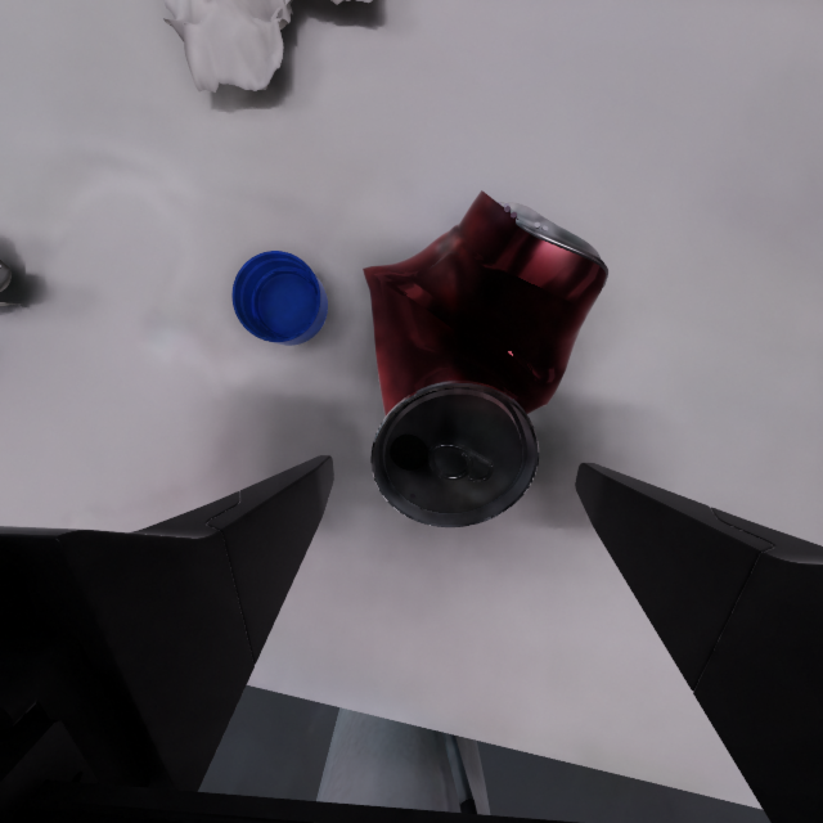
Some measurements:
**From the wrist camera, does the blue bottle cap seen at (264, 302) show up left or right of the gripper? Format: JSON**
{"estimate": "left"}

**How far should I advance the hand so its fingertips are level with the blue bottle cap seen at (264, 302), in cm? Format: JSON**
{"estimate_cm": 5.5}

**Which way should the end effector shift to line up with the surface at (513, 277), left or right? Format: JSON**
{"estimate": "right"}

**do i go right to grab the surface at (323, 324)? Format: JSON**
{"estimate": false}

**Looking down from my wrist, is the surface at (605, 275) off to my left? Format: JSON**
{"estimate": false}

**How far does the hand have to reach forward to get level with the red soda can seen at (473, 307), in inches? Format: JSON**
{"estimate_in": 0.9}

